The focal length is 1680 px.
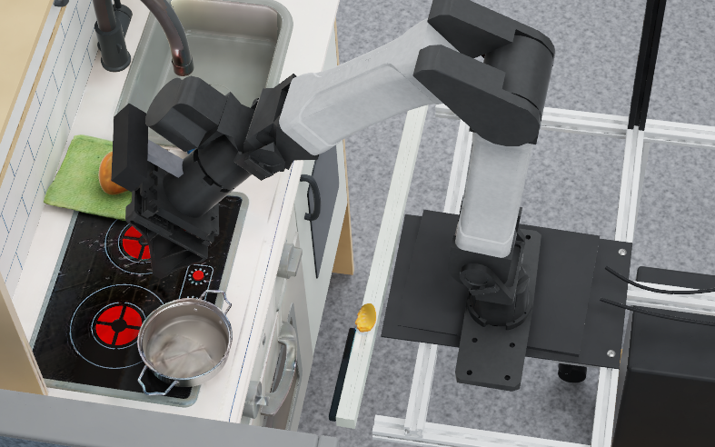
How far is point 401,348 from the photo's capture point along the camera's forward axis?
8.347 ft

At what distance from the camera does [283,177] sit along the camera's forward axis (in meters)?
1.941

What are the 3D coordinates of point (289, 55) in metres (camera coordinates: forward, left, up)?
(2.044, 0.083, 0.204)

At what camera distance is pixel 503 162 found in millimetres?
1560

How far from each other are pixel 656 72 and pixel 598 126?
88.1 centimetres

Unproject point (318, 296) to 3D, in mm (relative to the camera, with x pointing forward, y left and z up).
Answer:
(2291, 53, -100)

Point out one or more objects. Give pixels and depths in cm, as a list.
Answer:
- pan (197, 342): 181.3 cm

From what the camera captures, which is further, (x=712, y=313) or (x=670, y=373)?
(x=670, y=373)

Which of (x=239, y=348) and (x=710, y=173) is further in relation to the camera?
(x=710, y=173)

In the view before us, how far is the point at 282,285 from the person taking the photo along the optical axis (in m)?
1.994

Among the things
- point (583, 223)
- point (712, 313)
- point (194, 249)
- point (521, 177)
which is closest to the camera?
point (521, 177)

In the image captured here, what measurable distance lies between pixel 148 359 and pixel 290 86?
0.374m

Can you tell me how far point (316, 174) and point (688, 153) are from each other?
0.845 meters

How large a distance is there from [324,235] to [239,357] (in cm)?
48.0

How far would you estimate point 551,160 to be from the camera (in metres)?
2.734

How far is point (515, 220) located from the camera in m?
1.654

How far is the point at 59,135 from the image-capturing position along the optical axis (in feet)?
6.409

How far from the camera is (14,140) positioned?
5.302 ft
